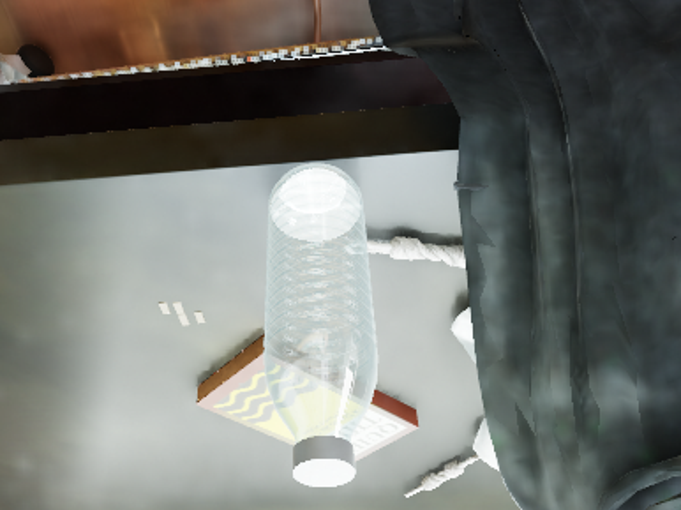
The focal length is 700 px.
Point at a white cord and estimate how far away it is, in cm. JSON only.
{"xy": [417, 253], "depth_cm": 48.2}
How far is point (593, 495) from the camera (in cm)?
32.2
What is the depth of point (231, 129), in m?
0.469
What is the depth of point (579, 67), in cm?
40.7
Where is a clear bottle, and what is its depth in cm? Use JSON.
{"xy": [299, 330], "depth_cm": 35.0}
